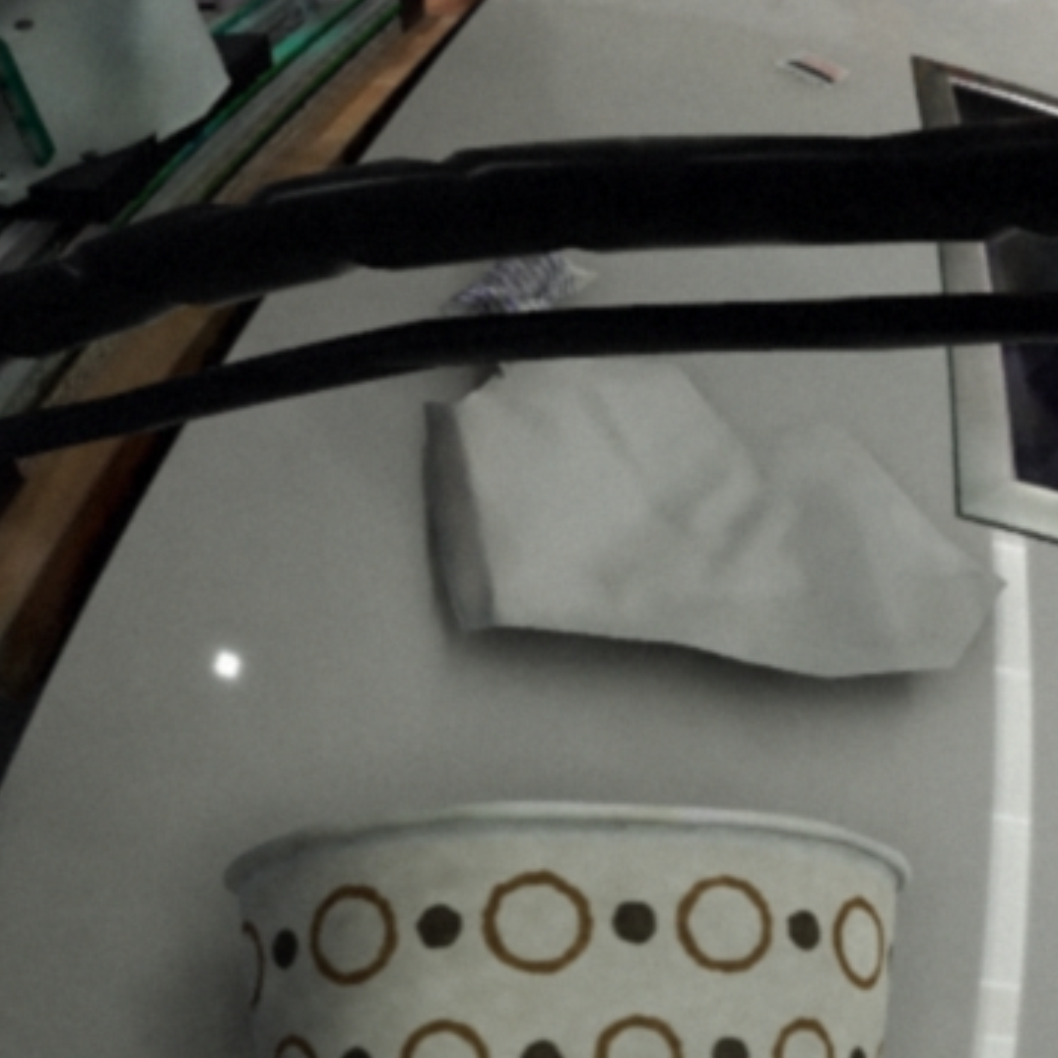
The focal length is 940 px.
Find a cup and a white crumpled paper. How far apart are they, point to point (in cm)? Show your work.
Cup: pixel (675, 1041), depth ≈ 11.3 cm
White crumpled paper: pixel (595, 456), depth ≈ 22.0 cm
Gap across the image ≈ 9.5 cm
Depth gap = 22.0 - 11.3 = 10.7 cm
Distance = √(gap across the image² + depth gap²) = √(9.5² + 10.7²) = 14.3 cm
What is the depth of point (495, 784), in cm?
18.7
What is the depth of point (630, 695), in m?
0.197
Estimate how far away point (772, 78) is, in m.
0.338
